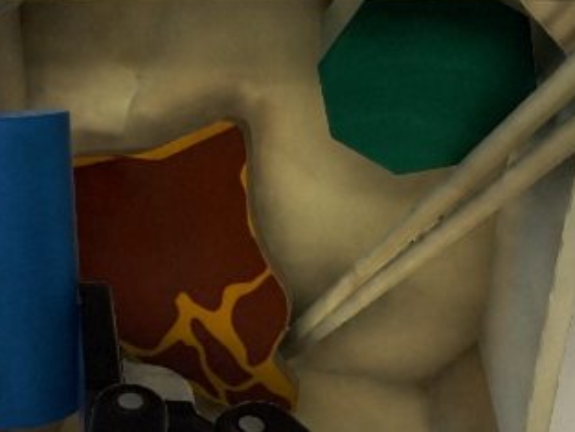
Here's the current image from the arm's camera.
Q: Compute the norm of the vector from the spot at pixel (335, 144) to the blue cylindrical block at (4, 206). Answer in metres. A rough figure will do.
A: 0.11 m
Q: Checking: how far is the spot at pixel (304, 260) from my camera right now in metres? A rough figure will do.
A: 0.26 m
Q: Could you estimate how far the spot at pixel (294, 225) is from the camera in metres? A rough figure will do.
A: 0.26 m
